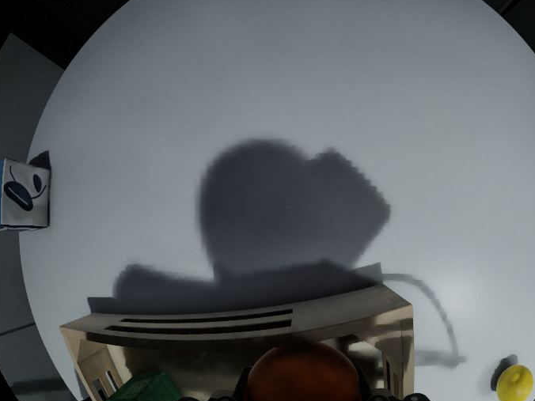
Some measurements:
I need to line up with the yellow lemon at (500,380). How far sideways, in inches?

9.4 in right

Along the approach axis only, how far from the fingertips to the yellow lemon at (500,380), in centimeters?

about 1.6 cm

